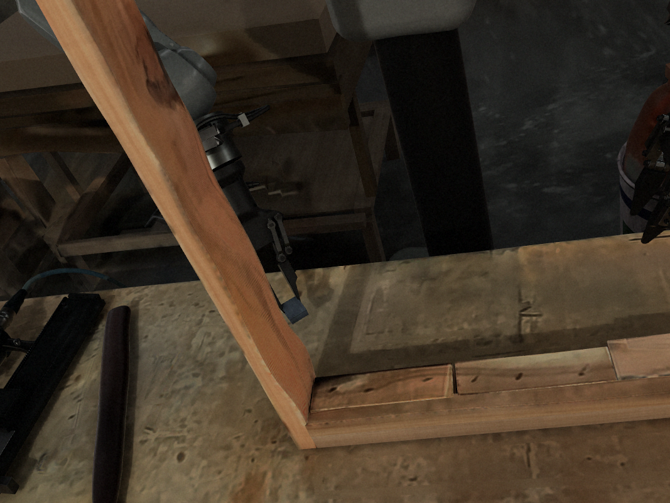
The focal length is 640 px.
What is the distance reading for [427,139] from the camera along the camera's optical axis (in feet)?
3.36

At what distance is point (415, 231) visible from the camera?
215.0 centimetres

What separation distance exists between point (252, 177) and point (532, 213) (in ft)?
3.14

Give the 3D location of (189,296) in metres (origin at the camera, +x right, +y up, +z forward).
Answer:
(-0.224, -0.070, 0.993)

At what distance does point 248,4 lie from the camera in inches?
64.87

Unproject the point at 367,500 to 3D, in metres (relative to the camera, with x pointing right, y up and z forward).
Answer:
(0.033, -0.257, 0.659)

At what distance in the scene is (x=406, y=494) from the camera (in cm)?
65.0

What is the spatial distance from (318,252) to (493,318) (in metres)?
1.46

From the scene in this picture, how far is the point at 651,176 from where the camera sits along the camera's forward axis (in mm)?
675

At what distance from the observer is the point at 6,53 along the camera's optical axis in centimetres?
178.8

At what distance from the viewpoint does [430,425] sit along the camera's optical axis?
2.196 feet

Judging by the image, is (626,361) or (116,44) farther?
(626,361)

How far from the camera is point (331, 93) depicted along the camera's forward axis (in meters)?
1.57

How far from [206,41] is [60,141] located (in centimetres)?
58.4

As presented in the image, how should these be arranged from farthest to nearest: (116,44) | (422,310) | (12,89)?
(12,89) > (422,310) > (116,44)

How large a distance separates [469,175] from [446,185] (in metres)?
0.04

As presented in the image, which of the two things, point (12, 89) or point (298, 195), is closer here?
point (12, 89)
